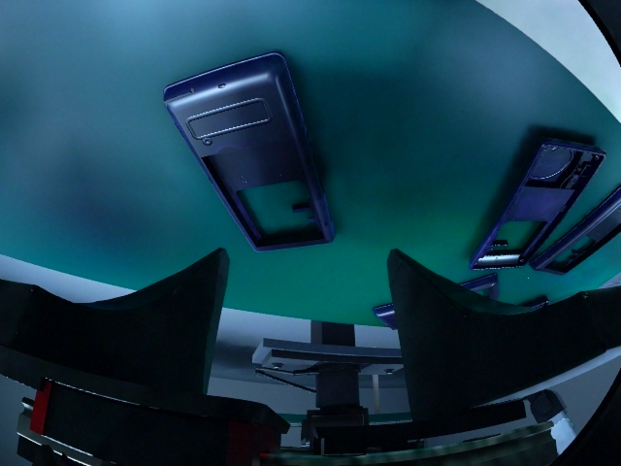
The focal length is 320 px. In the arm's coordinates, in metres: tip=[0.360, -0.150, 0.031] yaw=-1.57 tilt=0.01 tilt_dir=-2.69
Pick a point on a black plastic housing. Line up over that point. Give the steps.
Black plastic housing: at (609, 210)
Spot straight below the gripper: (308, 181)
Error right in the image ≈ 0.225 m
Error up in the image ≈ -0.002 m
Image right, in the arm's axes = (cos(yaw), sin(yaw)) = (cos(-1.57), sin(-1.57)) = (0.001, -1.000)
Image up, in the arm's axes = (-sin(yaw), cos(yaw)) = (1.000, 0.001)
Move = error right * image right + error up * image up = 0.225 * (0.001, -1.000) + (-0.002) * (1.000, 0.001) = (-0.002, -0.225) m
New position = tip + move = (0.360, -0.150) + (-0.002, -0.225) = (0.358, -0.375) m
Distance to move = sqrt((-0.002)^2 + (-0.225)^2) = 0.225 m
Lined up to begin with (within 0.02 m)? 0.225 >= 0.02, so no
